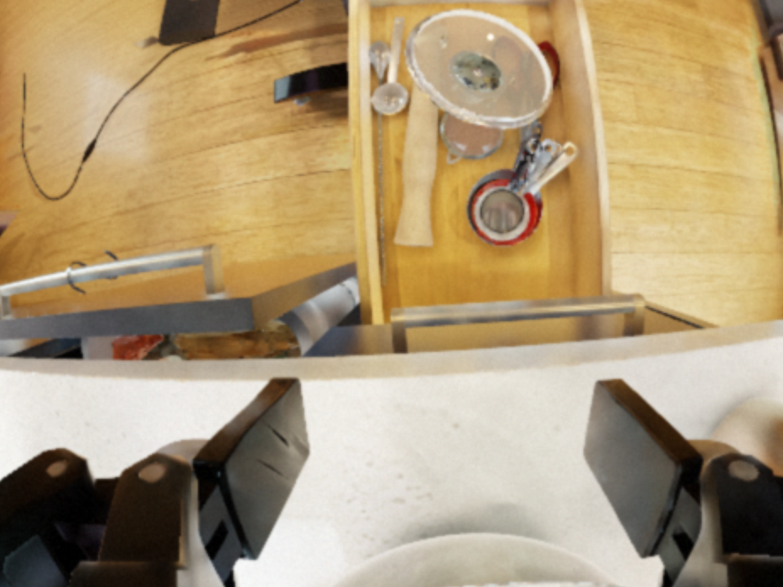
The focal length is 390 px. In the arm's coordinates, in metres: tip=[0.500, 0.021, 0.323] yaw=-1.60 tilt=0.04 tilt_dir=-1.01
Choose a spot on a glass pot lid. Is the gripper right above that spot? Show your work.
Glass pot lid: pixel (508, 66)
Spot straight below the gripper: (432, 270)
Offset right in the picture ≈ 0.089 m
Offset up in the picture ≈ 0.250 m
Picture right, in the arm's axes = (cos(yaw), sin(yaw)) = (cos(-1.60), sin(-1.60)) = (-0.029, -1.000)
Picture up, in the arm's axes = (-sin(yaw), cos(yaw)) = (1.000, -0.029)
Move = offset right · picture right + offset up · picture up = 0.089 · (-0.029, -1.000) + 0.250 · (1.000, -0.029) = (0.247, -0.096) m
New position = tip + move = (0.500, 0.021) + (0.247, -0.096) = (0.747, -0.075) m
Distance to move = √(0.247² + (-0.096)²) = 0.265 m
Lined up (within 0.02 m)? 0.265 ≥ 0.02, so no
